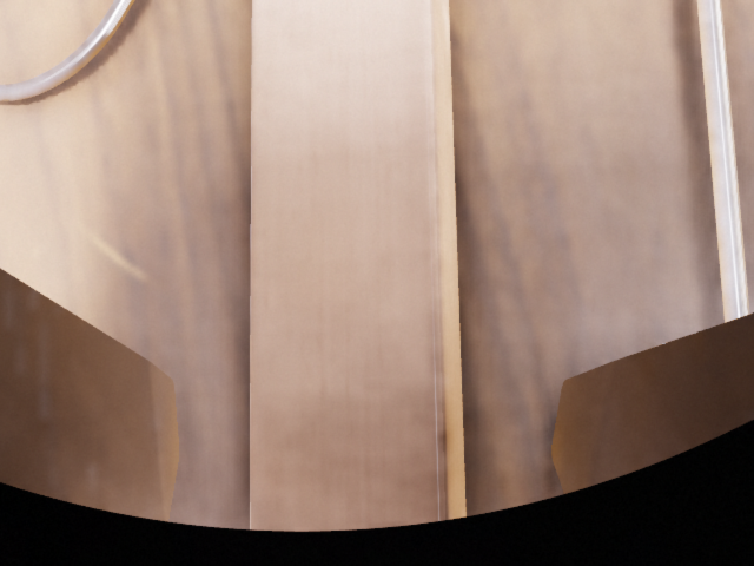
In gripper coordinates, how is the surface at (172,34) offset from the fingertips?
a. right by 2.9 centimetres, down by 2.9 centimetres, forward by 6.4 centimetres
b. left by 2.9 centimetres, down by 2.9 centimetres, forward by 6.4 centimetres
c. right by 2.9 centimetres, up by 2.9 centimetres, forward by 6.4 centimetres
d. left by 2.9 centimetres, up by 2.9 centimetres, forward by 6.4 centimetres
d. left by 2.9 centimetres, up by 2.9 centimetres, forward by 6.4 centimetres
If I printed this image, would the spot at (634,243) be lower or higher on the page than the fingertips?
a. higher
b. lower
a. higher
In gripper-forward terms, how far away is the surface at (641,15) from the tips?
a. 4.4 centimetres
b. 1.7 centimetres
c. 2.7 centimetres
a. 4.4 centimetres
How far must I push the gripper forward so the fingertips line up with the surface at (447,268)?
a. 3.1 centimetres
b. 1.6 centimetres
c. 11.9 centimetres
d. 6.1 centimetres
b. 1.6 centimetres
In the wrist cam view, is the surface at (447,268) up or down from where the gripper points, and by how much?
up by 1.1 centimetres
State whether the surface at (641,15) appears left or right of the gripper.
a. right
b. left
a. right
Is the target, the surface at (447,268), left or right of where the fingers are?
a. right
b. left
a. right
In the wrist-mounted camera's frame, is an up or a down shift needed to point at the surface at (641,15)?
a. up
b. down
a. up
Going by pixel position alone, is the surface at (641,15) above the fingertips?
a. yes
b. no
a. yes
